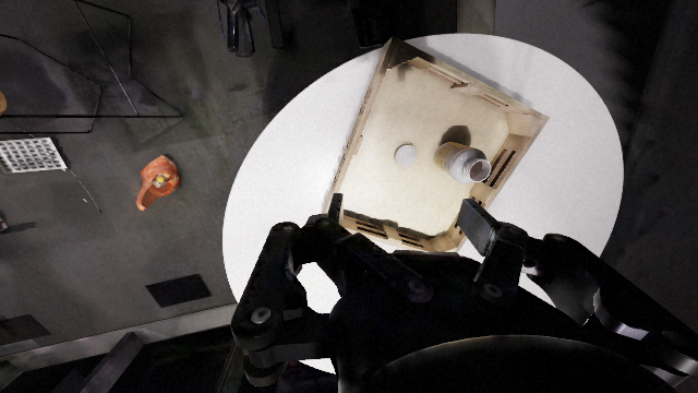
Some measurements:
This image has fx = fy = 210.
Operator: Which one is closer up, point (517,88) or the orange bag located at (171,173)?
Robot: Point (517,88), it seems.
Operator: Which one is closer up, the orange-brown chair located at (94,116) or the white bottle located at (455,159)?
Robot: The white bottle, it seems.
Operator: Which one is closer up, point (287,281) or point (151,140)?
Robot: Point (287,281), it seems.
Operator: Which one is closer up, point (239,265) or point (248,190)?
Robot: Point (248,190), it seems.
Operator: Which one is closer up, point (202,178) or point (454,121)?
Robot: Point (454,121), it seems.
